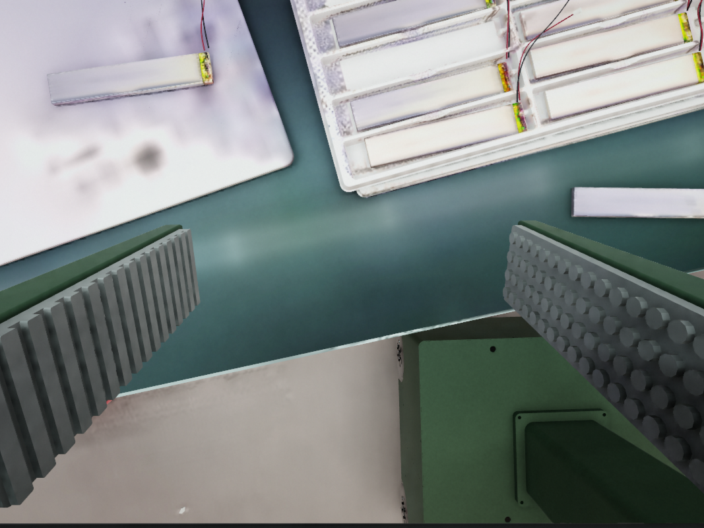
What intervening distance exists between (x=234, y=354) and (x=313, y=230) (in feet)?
0.394

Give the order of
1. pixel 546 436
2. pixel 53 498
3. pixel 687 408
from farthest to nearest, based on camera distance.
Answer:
pixel 53 498 → pixel 546 436 → pixel 687 408

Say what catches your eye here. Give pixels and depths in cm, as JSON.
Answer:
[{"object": "silver cells", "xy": [676, 70], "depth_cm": 31.2}]

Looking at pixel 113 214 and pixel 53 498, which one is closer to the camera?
pixel 113 214

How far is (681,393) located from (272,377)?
108.1 centimetres

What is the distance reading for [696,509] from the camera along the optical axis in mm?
495

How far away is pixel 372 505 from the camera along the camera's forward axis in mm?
1075

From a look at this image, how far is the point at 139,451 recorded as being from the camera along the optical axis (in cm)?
104.4

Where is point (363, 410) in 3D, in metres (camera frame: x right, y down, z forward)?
(0.031, 0.405, 1.072)

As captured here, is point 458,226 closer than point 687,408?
No

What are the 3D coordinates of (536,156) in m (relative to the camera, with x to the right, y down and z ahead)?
(0.151, -0.089, 0.324)

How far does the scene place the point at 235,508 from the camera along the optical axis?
3.468ft

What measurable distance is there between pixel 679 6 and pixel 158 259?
0.424 m

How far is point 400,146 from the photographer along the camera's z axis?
30.4 cm

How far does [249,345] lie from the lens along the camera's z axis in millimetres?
314

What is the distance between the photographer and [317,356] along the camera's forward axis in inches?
41.94

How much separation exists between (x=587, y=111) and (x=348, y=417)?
95.3cm

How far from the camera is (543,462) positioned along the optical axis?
692 mm
